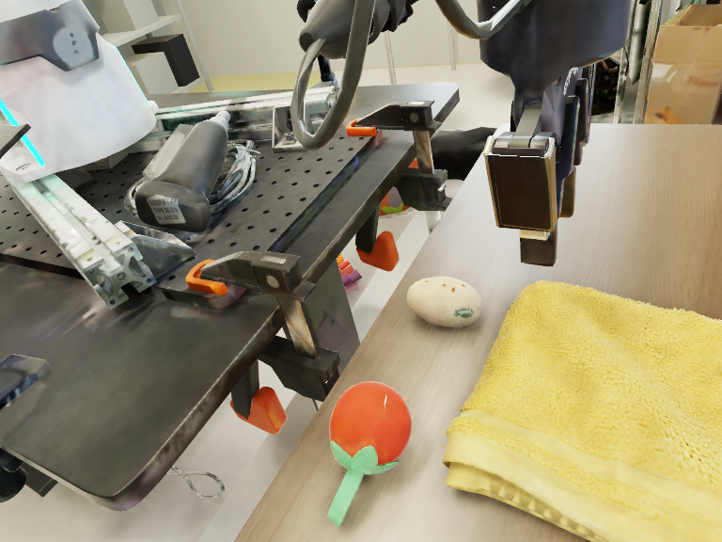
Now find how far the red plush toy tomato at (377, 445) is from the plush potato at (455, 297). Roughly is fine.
around 14 cm

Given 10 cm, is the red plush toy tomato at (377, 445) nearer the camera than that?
nope

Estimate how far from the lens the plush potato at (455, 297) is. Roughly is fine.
around 38 cm

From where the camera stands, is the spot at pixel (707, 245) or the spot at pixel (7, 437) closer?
the spot at pixel (7, 437)

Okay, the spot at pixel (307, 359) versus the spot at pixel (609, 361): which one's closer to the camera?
the spot at pixel (609, 361)

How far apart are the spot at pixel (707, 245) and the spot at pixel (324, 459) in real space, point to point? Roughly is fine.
around 36 cm

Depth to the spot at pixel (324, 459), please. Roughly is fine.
around 33 cm

